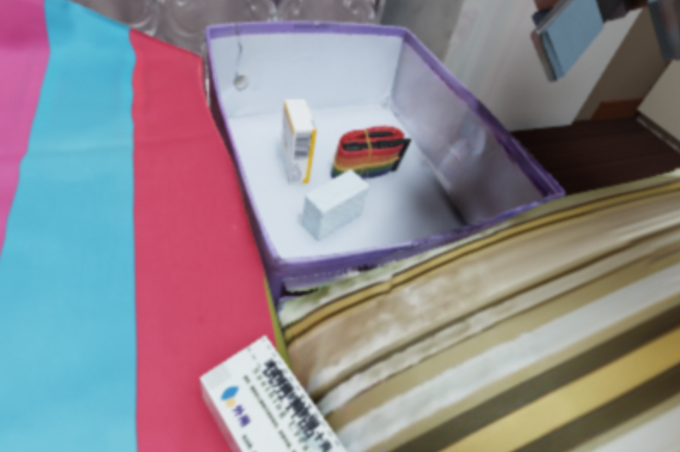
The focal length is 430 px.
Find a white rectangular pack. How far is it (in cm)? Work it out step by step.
Location: (292, 154)
Edges: (298, 99), (298, 184)
Size in the image = 184 − 99 = 85 px
True size ≈ 8.8 cm
Distance = focal length × true size / size in the image = 430 × 8.8 / 85 = 44.5 cm
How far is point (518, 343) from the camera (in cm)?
18.3
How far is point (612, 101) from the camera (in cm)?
155.0
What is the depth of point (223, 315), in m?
0.23
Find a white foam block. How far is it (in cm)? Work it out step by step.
Location: (348, 194)
Edges: (301, 224), (367, 183)
Size in the image = √((367 − 301)² + (224 − 183)²) = 78 px
True size ≈ 7.4 cm
Distance = focal length × true size / size in the image = 430 × 7.4 / 78 = 40.8 cm
